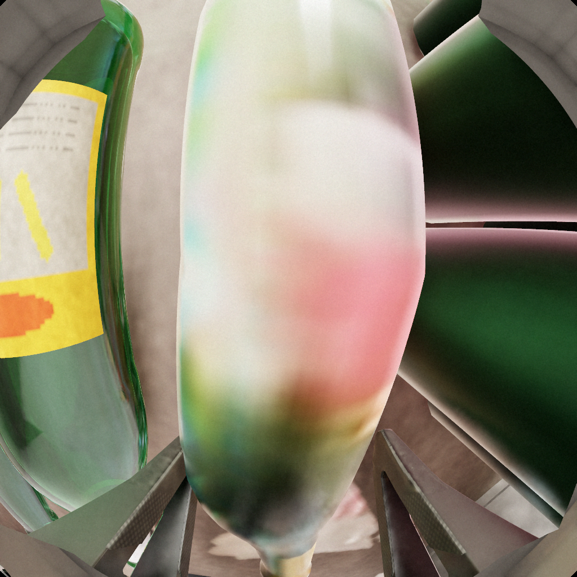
- Estimate the camera's range to the glass bottle at column 298, row 432. Use inches. Roughly is fine. Digits only.
= 2
- Please tell me whether the point at column 414, row 338 or the point at column 284, row 427 is farther from the camera.
= point at column 414, row 338
- Checking: how far is the point at column 427, row 317 from my camera right now, in inches? Roughly is fine. Digits only.
= 3
- Can you tell how far the point at column 181, row 493 is from the camera, in inches? Roughly is fine. Digits only.
= 3
